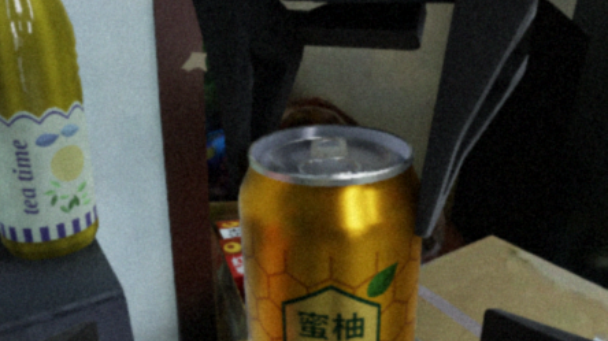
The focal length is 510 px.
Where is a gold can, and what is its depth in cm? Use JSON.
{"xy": [338, 225], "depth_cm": 15.2}
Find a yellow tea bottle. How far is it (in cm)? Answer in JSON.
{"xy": [43, 170], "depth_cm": 28.9}
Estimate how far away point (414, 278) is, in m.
0.173
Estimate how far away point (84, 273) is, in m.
0.298
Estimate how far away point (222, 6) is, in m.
0.174
